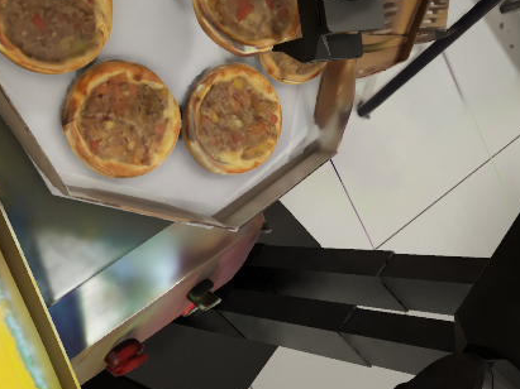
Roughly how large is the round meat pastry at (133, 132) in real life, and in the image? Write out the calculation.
Actual size ≈ 10.4 cm
Edge pixels: (78, 77), (163, 162)
Size in pixels = √((163 − 78)² + (162 − 77)²) = 120 px
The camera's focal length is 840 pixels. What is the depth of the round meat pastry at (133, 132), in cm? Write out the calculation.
Distance from the camera = focal length × actual size ÷ size in pixels = 840 × 10.4 ÷ 120 = 72.8 cm
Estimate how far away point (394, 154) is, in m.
2.307
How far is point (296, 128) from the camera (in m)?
0.840
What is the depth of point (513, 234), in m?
0.762
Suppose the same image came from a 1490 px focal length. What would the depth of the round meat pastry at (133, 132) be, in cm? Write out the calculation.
Distance from the camera = focal length × actual size ÷ size in pixels = 1490 × 10.4 ÷ 120 = 129.1 cm
